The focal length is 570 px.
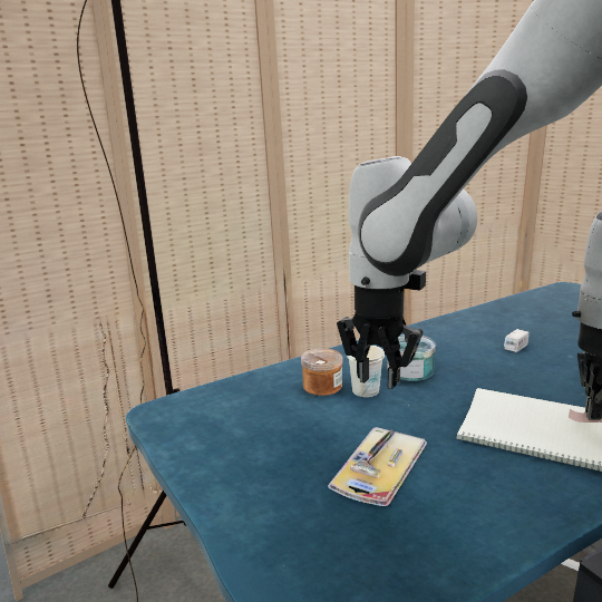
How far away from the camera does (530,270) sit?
2189 millimetres

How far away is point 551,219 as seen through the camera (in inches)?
81.99

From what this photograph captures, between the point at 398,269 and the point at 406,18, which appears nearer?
the point at 398,269

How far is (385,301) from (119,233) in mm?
903

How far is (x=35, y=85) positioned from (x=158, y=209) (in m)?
0.403

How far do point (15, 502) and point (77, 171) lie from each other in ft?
2.921

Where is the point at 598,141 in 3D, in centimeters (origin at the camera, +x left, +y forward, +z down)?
(-97.0, 190.9, -52.1)

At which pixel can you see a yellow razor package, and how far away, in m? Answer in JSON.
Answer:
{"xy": [381, 478], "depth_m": 0.874}

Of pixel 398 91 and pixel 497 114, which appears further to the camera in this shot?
pixel 398 91

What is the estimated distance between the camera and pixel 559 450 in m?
0.921

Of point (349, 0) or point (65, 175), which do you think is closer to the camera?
point (65, 175)

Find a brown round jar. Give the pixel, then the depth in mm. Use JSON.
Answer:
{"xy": [310, 378], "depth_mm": 1139}

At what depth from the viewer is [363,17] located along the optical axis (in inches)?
68.87

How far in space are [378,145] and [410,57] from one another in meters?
0.286

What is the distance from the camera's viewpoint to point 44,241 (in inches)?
54.52

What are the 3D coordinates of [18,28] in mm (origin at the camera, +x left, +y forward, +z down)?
(613, 1249, -590)

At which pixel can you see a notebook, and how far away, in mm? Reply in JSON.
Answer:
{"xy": [522, 423], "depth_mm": 1004}

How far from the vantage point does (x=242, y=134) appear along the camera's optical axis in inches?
64.02

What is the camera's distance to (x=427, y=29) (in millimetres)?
1846

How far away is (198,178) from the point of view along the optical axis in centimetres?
158.0
